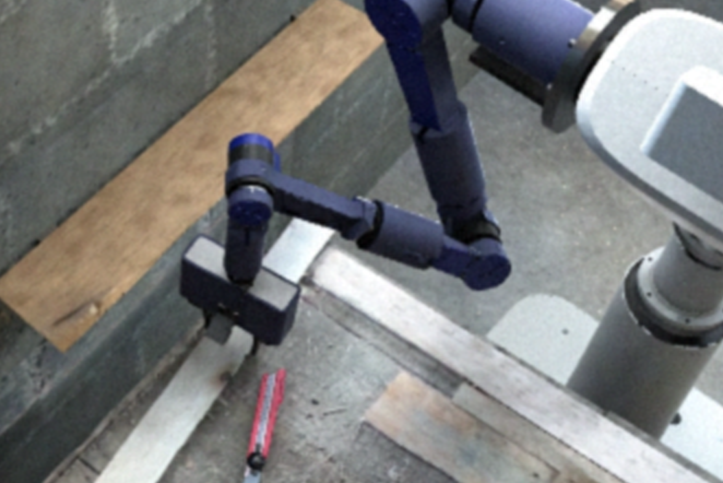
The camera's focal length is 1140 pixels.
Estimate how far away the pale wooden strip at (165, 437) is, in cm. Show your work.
True span ~ 6.7 cm
Opposite edges: (140, 419), (181, 449)
Span in pixels = sqrt((181 - 140)**2 + (449 - 419)**2) = 51 px
Depth = focal length * true span / span in pixels = 1140 * 6.7 / 51 = 149.8 cm
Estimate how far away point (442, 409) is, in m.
1.510
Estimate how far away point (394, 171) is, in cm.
273.3
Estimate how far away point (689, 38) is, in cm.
110.7
